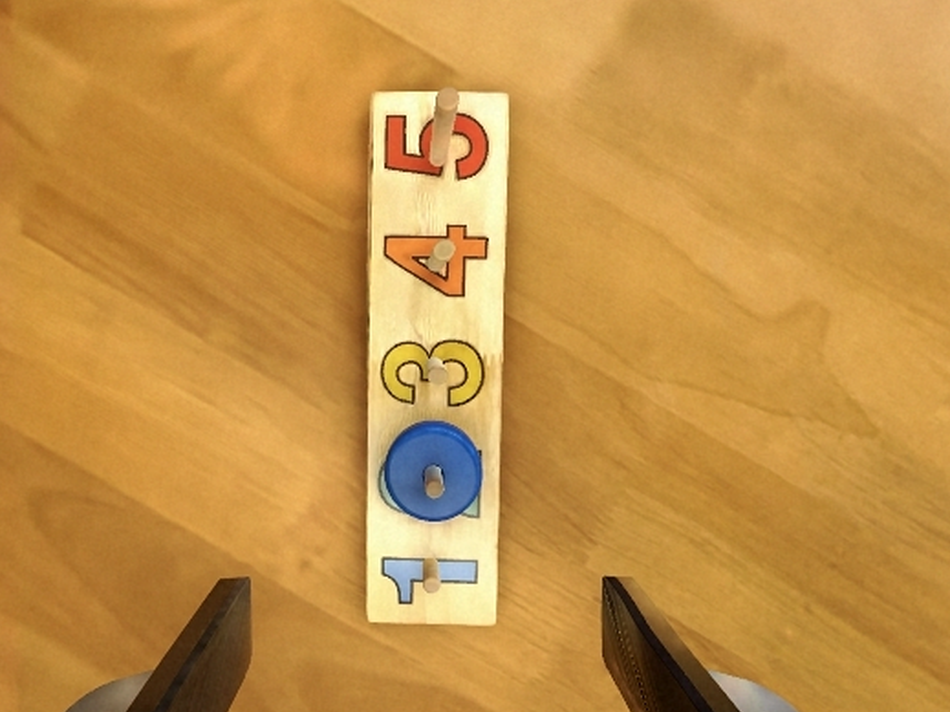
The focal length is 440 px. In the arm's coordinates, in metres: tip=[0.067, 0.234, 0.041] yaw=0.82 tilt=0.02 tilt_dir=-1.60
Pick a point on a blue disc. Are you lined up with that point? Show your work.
Blue disc: at (445, 453)
Where the gripper would land: (424, 496)
Offset right in the picture: about 0.008 m
Offset up in the picture: about 0.017 m
Picture right, in the arm's axes = (cos(yaw), sin(yaw)) = (cos(0.82), sin(0.82)) = (0.682, 0.731)
Picture up, in the arm's axes = (-sin(yaw), cos(yaw)) = (-0.731, 0.682)
Move = offset right * picture right + offset up * picture up = 0.008 * (0.682, 0.731) + 0.017 * (-0.731, 0.682) = (-0.007, 0.017) m
New position = tip + move = (0.067, 0.234) + (-0.007, 0.017) = (0.060, 0.251) m
Distance to move = sqrt((-0.007)^2 + 0.017^2) = 0.018 m
Lined up (within 0.02 m)? 0.018 < 0.02, so yes
